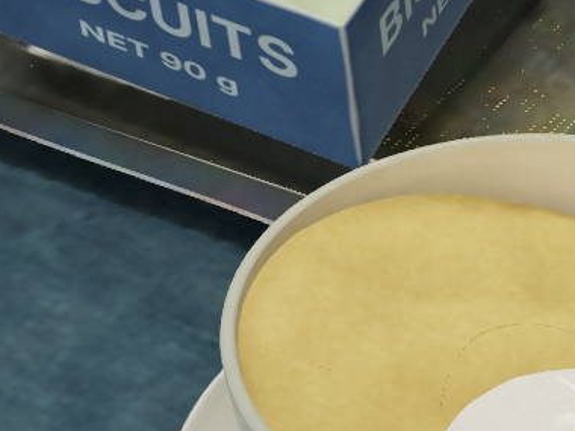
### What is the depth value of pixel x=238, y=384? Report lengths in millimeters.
659 millimetres.

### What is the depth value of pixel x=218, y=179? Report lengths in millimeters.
774 millimetres.

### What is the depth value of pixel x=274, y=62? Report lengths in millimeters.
756 millimetres.

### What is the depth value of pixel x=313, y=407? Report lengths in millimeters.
670 millimetres.

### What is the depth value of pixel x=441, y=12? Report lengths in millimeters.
780 millimetres.

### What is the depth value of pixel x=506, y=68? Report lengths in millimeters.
826 millimetres.

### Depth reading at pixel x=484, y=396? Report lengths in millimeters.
676 millimetres.

